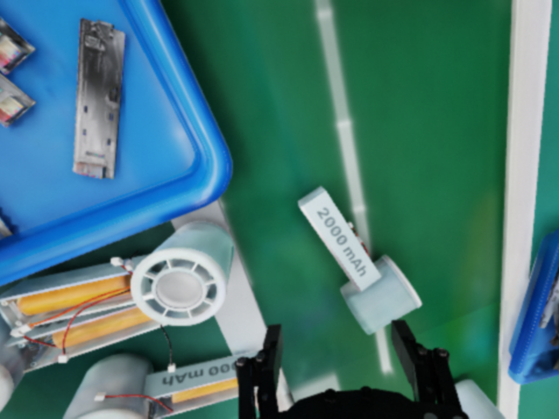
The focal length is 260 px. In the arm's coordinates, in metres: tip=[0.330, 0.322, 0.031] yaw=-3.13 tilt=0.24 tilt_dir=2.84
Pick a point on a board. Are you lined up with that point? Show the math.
Board: pixel (2, 47)
Going straight down, the gripper lands at: (305, 259)
Offset right in the image ≈ -0.168 m
Offset up in the image ≈ 0.174 m
Image right, in the arm's axes = (cos(yaw), sin(yaw)) = (cos(-3.13), sin(-3.13)) = (-1.000, -0.012)
Image up, in the arm's axes = (-sin(yaw), cos(yaw)) = (0.012, -1.000)
Move = offset right × image right + offset up × image up = -0.168 × (-1.000, -0.012) + 0.174 × (0.012, -1.000) = (0.170, -0.172) m
Target = tip + move = (0.330, 0.322) + (0.170, -0.172) = (0.500, 0.150) m
Distance to move = √(0.170² + (-0.172)²) = 0.242 m
Lined up (within 0.02 m)? 0.242 ≥ 0.02, so no
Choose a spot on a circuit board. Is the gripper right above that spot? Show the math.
Circuit board: pixel (108, 59)
Going straight down, the gripper lands at: (305, 259)
Offset right in the image ≈ -0.121 m
Offset up in the image ≈ 0.170 m
Image right, in the arm's axes = (cos(yaw), sin(yaw)) = (cos(-3.13), sin(-3.13)) = (-1.000, -0.012)
Image up, in the arm's axes = (-sin(yaw), cos(yaw)) = (0.012, -1.000)
Move = offset right × image right + offset up × image up = -0.121 × (-1.000, -0.012) + 0.170 × (0.012, -1.000) = (0.123, -0.169) m
Target = tip + move = (0.330, 0.322) + (0.123, -0.169) = (0.453, 0.153) m
Distance to move = √(0.123² + (-0.169)²) = 0.209 m
Lined up (within 0.02 m)? 0.209 ≥ 0.02, so no
